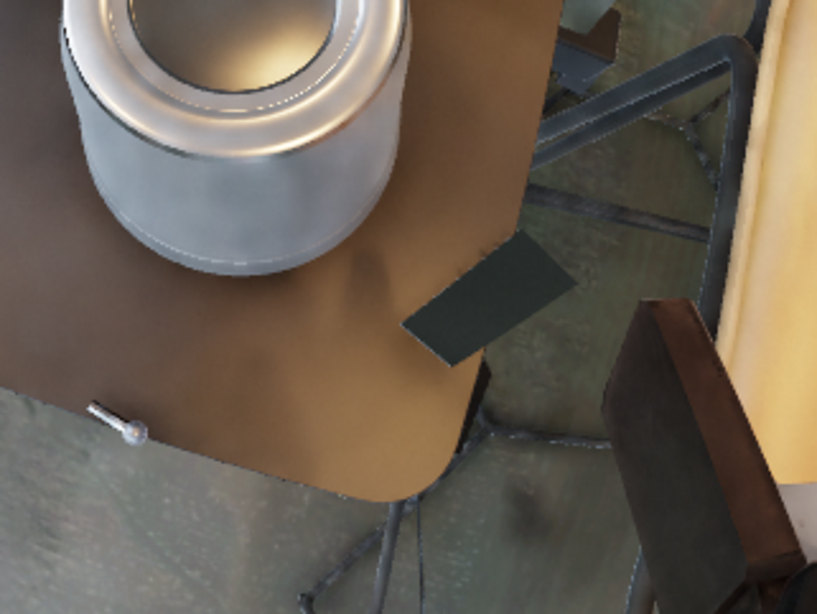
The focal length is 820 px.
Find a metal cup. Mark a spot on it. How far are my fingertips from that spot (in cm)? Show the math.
Where the fingertips would meet: pixel (294, 285), depth ≈ 10.6 cm
Metal cup: pixel (194, 26), depth ≈ 13.0 cm
Forward = object depth − fingertip depth = 13.0 − 10.6 = 2.4 cm
Right of the fingertips ≈ -1.6 cm
Down from the fingertips ≈ -3.9 cm
Distance = √(forward² + right² + down²) = √(2.4² + (-1.6)² + (-3.9)²) = 4.9 cm
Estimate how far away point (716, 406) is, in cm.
7.5
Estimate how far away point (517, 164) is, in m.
0.201
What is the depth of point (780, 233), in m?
0.222
